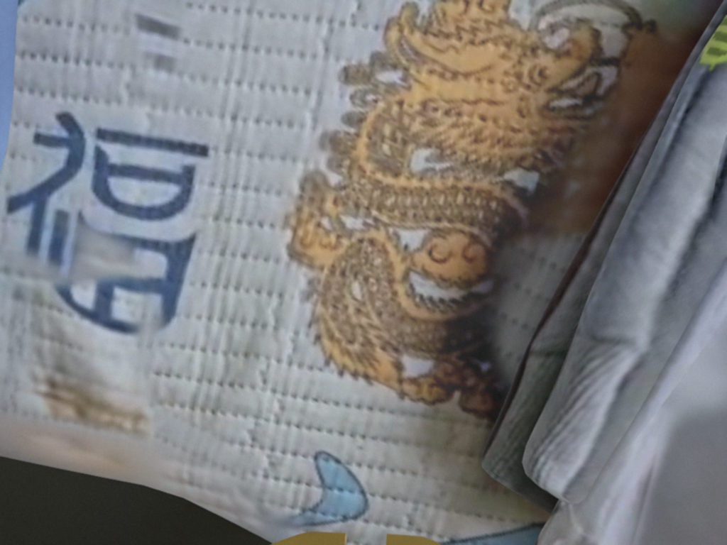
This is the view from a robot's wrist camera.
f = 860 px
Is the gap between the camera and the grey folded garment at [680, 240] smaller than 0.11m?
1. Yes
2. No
2. No

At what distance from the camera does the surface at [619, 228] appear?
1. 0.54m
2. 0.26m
2. 0.26m

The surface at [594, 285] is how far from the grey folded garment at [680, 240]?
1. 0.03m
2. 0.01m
1. 0.03m

